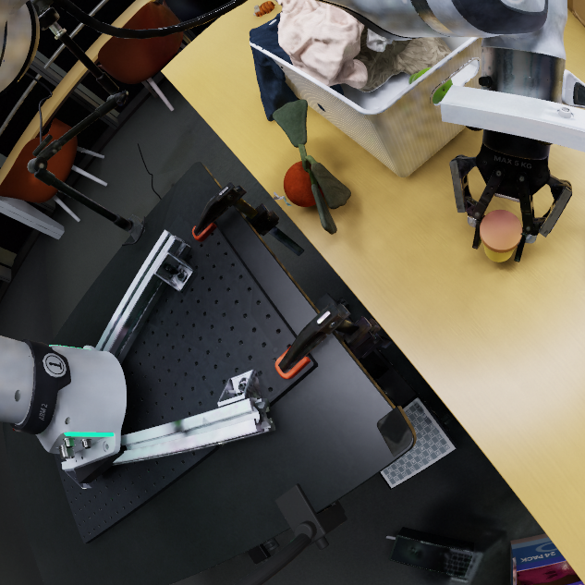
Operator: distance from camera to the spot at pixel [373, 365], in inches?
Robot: 37.7 in.
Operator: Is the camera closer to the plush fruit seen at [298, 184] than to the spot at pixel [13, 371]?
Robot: Nope.
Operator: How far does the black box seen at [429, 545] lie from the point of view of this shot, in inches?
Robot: 34.3 in.
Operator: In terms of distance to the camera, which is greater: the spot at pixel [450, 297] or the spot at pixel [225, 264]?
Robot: The spot at pixel [225, 264].
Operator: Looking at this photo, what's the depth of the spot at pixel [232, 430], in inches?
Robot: 15.4 in.
